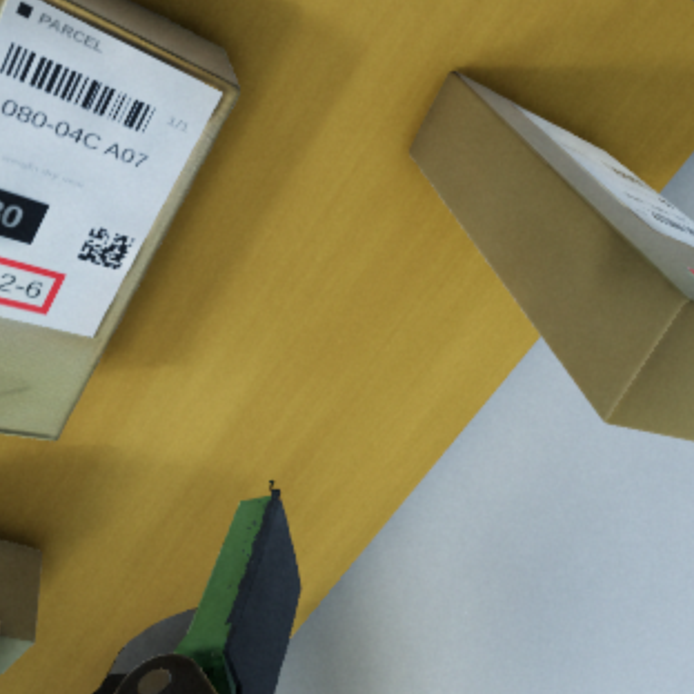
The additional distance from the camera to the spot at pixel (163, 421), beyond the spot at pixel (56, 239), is 14.2 centimeters.
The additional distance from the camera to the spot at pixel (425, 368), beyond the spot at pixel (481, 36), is 13.9 centimeters.
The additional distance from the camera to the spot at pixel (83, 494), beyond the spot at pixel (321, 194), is 9.1 centimeters.
